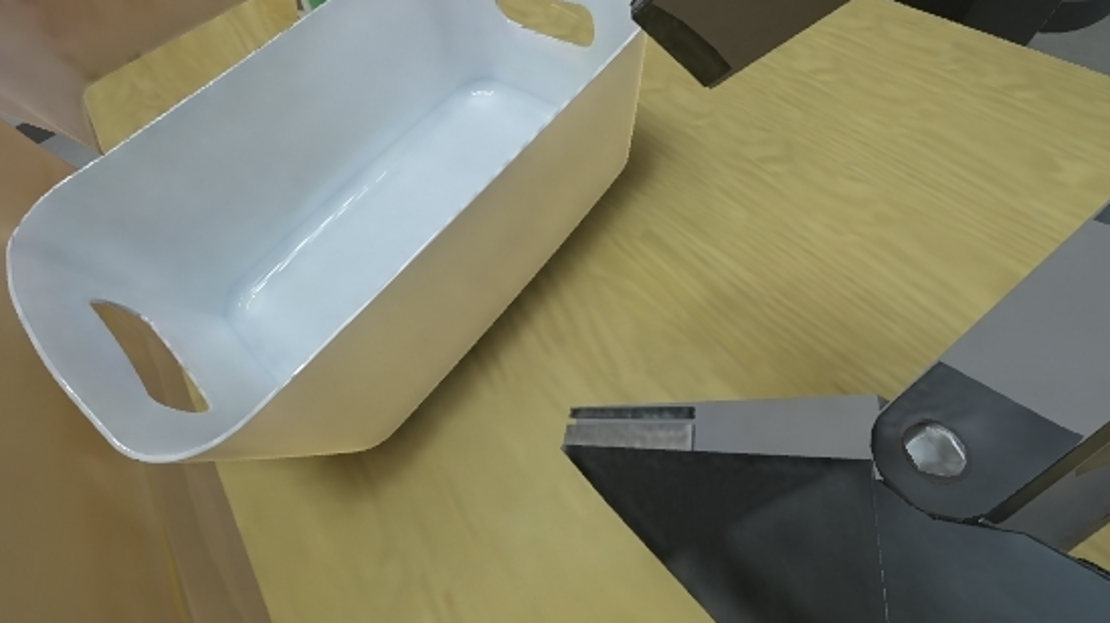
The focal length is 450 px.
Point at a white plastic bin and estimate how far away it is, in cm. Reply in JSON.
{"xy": [336, 270], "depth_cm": 32.2}
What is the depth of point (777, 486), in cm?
3.7
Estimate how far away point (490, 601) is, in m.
0.214
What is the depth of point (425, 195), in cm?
34.6
